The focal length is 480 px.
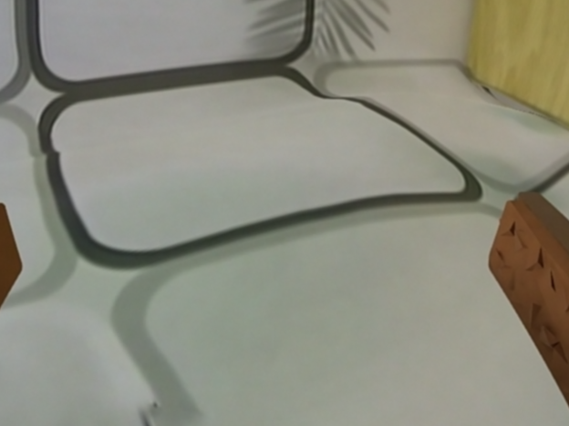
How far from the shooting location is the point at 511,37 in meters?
0.379

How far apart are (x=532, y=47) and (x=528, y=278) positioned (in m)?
0.386

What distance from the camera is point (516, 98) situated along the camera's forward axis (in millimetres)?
393

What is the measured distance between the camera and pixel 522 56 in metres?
0.374

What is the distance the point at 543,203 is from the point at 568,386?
0.028 m

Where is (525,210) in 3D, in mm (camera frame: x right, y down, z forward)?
(35, 0, 63)

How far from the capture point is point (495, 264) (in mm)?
67

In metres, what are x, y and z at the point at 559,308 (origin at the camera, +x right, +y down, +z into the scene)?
(0.034, 0.012, 0.051)

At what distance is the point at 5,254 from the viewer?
60 mm

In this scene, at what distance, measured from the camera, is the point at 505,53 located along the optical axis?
0.389 m

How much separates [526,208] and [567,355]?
0.89 inches

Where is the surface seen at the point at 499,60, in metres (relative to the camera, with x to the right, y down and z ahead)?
(0.202, -0.139, 0.398)

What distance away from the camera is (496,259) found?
67 mm

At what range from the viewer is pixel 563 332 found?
0.050 m

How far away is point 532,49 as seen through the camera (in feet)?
1.187
